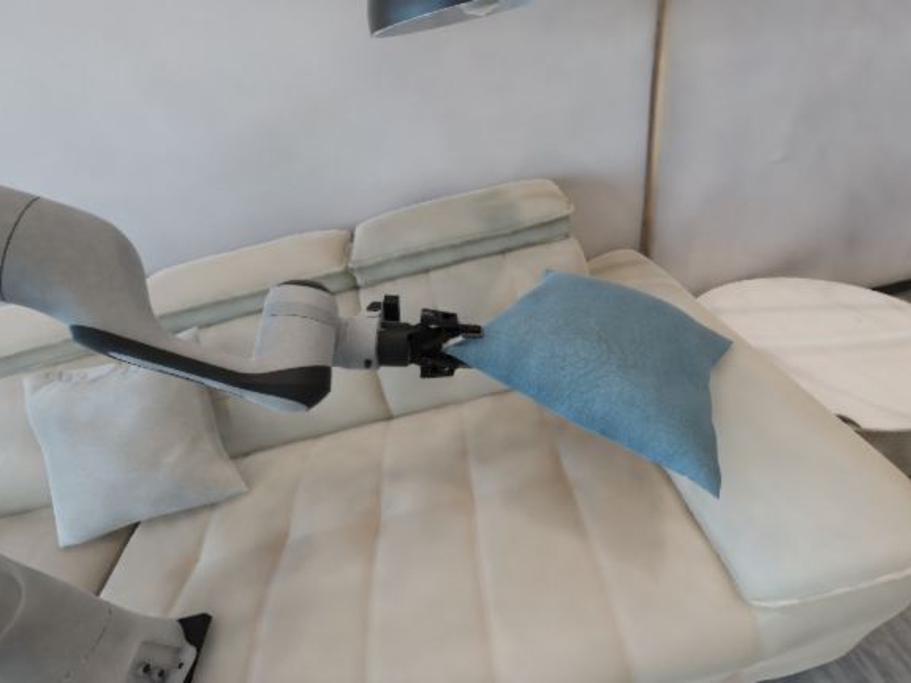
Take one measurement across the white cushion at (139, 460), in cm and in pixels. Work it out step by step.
Actual size ≈ 35.8 cm
Edges: (116, 363), (153, 516)
Size in the image = √((153 − 116)² + (516 − 363)²) = 157 px
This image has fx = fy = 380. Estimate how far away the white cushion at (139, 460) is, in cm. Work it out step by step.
Distance = focal length × actual size ÷ size in the image = 380 × 35.8 ÷ 157 = 86.6 cm
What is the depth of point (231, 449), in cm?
101.4
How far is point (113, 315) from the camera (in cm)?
38.0
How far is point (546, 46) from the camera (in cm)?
93.3
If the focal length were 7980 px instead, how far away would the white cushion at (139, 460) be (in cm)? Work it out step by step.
Distance = focal length × actual size ÷ size in the image = 7980 × 35.8 ÷ 157 = 1819.6 cm
